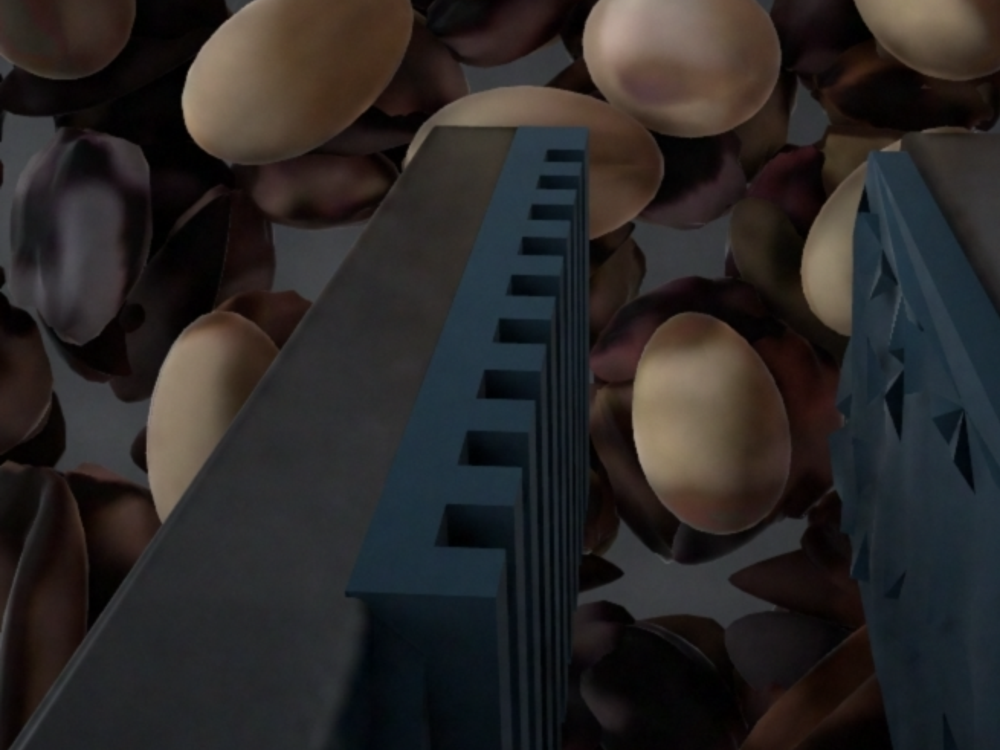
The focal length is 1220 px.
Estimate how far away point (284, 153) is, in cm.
9.5
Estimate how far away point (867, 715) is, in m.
0.077
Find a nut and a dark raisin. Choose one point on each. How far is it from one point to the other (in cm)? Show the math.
Nut: pixel (700, 367), depth ≈ 8.7 cm
Dark raisin: pixel (100, 260), depth ≈ 9.5 cm
Difference across the image ≈ 4.7 cm
Depth difference = 9.5 − 8.7 = 0.8 cm
Distance = √(difference across the image² + depth difference²) = √(4.7² + 0.8²) = 4.8 cm
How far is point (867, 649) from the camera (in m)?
0.084
